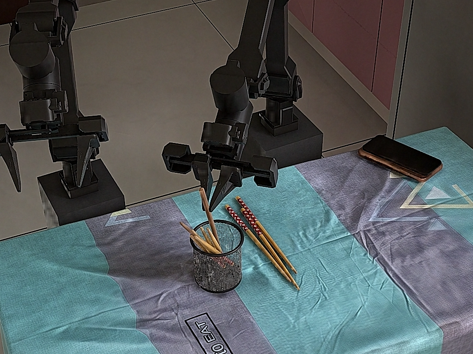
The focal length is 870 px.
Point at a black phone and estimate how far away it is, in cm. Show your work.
Position in the image: (407, 161)
Opposite edges: (365, 143), (436, 173)
Size in the image = sqrt((436 - 365)^2 + (173 - 143)^2) = 77 px
True size ≈ 16.0 cm
Distance = focal length * true size / size in the image = 870 * 16.0 / 77 = 180.8 cm
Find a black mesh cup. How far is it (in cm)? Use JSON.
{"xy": [222, 280], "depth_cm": 149.4}
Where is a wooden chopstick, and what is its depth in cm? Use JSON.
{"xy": [282, 265], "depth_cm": 155.1}
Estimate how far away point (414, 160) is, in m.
1.75
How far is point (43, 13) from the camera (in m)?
1.32
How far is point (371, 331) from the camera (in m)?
1.44
